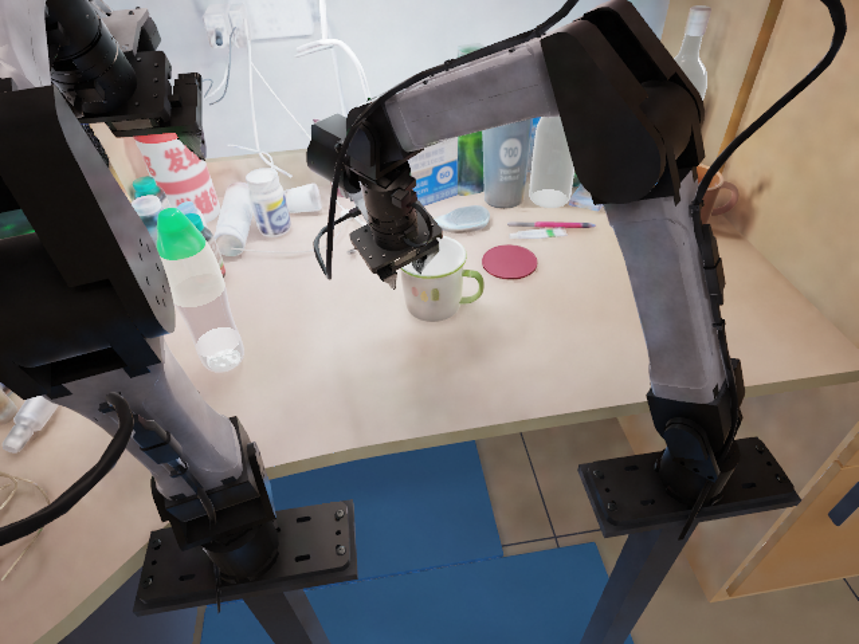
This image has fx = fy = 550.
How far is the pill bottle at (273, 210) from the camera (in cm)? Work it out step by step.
Physical size ~ 5.7 cm
Edge pixels: (253, 215), (287, 208)
Size in the image = sqrt((287 - 253)**2 + (215 - 208)**2) = 35 px
Depth = focal length * physical size / size in the image = 550 * 5.7 / 35 = 89.6 cm
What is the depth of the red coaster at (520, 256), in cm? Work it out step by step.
Physical size ~ 9.0 cm
Edge pixels: (482, 262), (538, 262)
Size in the image = 538 - 482 = 56 px
Depth = focal length * physical size / size in the image = 550 * 9.0 / 56 = 88.4 cm
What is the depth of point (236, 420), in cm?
47.7
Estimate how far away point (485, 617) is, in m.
1.17
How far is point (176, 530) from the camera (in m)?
0.47
